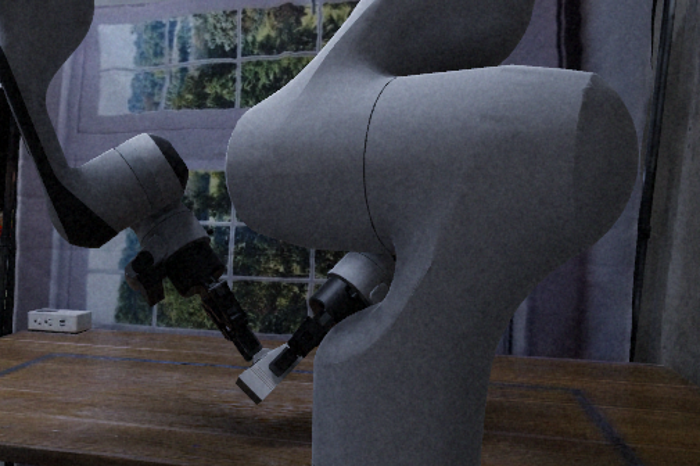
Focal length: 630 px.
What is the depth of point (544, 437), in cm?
89.1
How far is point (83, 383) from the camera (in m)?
1.127
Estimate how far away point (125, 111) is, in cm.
160.9
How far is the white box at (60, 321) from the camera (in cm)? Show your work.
Physical span ~ 15.3 cm
Opposite edges: (28, 319), (91, 323)
Span in the image = sqrt((91 - 28)**2 + (323 - 319)**2) = 63 px
Distance from the camera = focal length * physical span / span in the image = 630 * 15.3 / 63 = 153.0 cm
